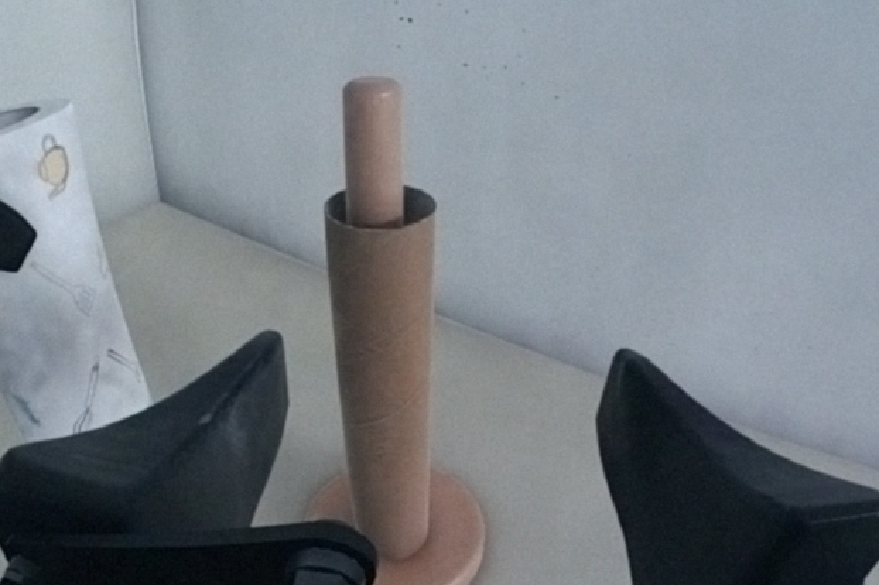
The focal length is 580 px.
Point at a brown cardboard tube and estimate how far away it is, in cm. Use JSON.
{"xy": [378, 301], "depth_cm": 25.0}
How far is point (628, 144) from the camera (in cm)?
45.2
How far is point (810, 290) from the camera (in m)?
0.407
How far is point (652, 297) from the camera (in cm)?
49.2
